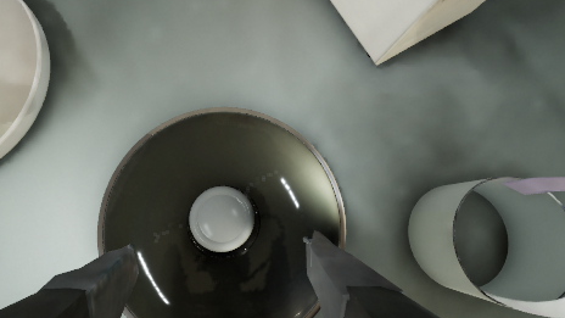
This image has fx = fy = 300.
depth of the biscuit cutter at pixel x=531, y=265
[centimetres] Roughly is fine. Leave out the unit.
16

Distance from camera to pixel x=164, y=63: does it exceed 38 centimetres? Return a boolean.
false

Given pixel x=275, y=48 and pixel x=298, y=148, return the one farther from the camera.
pixel x=275, y=48

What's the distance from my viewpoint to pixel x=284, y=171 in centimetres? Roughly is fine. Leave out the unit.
15

